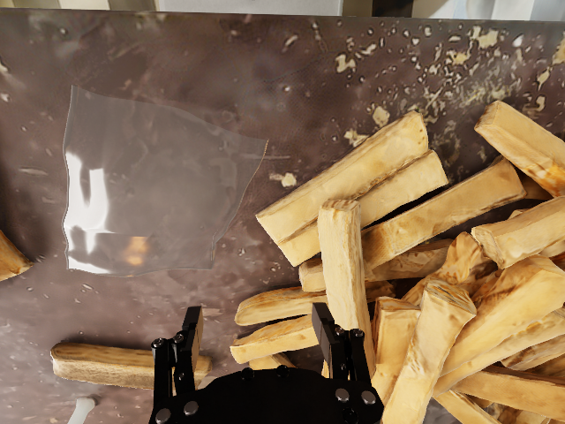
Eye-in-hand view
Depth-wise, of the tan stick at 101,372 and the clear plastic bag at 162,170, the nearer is the clear plastic bag.
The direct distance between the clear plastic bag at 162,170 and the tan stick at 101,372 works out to 27.5cm.
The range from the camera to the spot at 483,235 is 25.6cm.
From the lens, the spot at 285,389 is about 11.1cm away.
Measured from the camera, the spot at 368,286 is 31.1cm away.
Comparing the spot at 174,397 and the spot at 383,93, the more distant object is the spot at 383,93.
